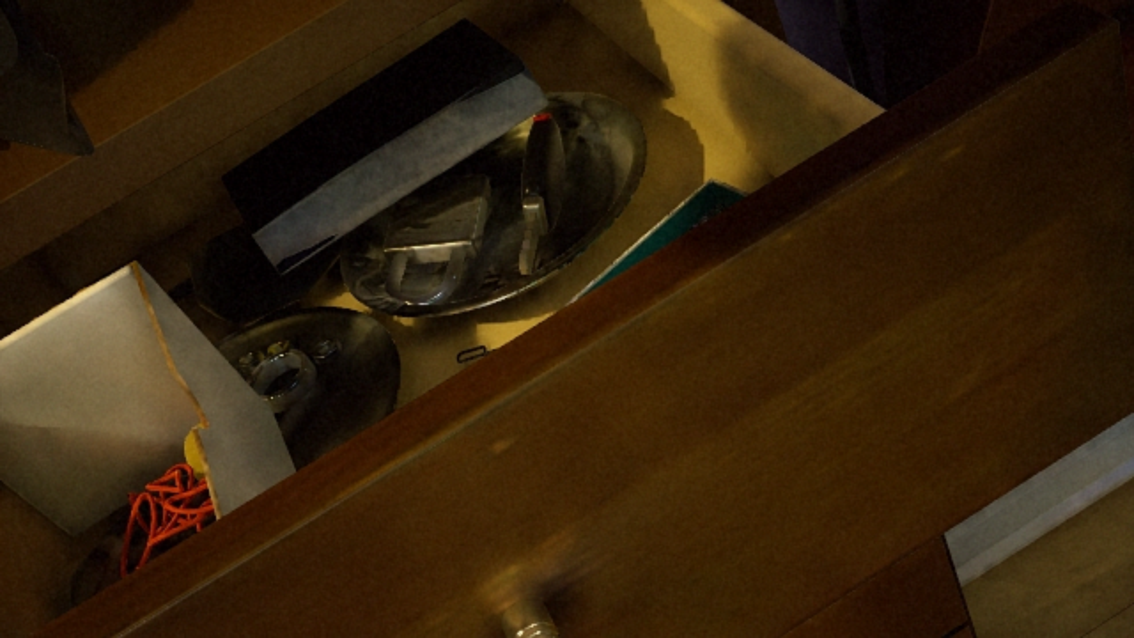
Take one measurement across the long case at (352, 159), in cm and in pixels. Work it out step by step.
True span ≈ 12.5 cm
Endpoints: (248, 227), (516, 55)
Span in pixels = √((516 - 248)² + (227 - 55)²) = 318 px
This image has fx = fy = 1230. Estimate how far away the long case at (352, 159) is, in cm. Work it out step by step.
Depth = focal length · true span / span in pixels = 1230 · 12.5 / 318 = 48.3 cm
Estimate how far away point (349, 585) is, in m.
0.260
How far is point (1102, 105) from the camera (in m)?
0.270
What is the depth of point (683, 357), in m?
0.262
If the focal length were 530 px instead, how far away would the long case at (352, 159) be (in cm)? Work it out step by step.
Depth = focal length · true span / span in pixels = 530 · 12.5 / 318 = 20.8 cm
